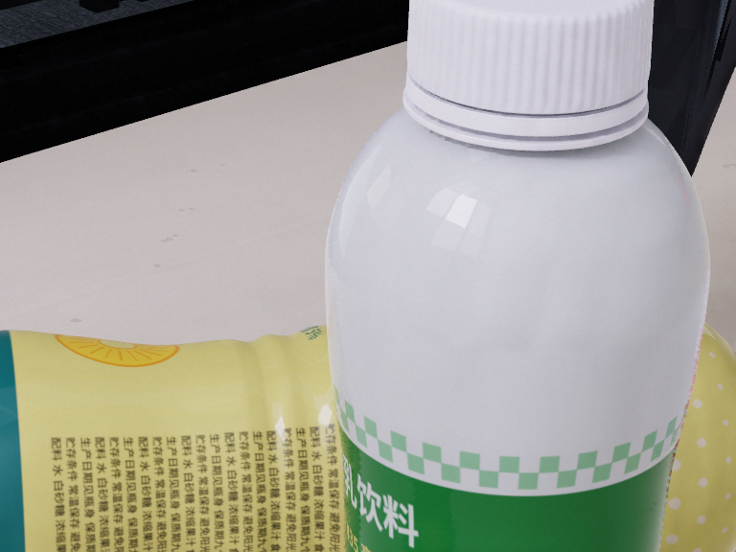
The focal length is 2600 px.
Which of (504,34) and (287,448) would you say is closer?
(504,34)

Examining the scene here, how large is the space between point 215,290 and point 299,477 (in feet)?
0.620

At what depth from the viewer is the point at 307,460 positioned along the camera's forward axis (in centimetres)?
52.4

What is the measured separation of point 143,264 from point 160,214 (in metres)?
0.035

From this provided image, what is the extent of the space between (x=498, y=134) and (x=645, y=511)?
2.85 inches

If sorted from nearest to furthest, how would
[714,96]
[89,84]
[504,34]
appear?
[504,34] → [714,96] → [89,84]

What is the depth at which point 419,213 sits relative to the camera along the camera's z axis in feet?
1.340

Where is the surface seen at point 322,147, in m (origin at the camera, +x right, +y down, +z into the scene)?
(-0.014, -0.040, 0.802)

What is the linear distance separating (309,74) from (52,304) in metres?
0.190

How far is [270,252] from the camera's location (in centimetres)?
73.0

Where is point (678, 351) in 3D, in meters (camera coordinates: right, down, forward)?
(0.050, 0.012, 0.420)

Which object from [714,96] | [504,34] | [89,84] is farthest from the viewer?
[89,84]

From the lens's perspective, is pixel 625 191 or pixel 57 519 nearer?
pixel 625 191

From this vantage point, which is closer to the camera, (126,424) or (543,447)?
(543,447)

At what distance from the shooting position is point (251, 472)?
1.712ft

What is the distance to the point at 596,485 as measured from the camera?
42.2 centimetres

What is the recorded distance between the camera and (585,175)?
407 mm

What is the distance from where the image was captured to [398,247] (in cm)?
41.0

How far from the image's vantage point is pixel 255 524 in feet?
1.716

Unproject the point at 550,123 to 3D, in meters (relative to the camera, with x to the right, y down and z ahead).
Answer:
(0.028, -0.024, 0.403)

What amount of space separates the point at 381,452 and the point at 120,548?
0.108m

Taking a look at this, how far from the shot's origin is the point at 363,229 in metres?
0.416

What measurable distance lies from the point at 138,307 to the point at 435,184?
297 mm
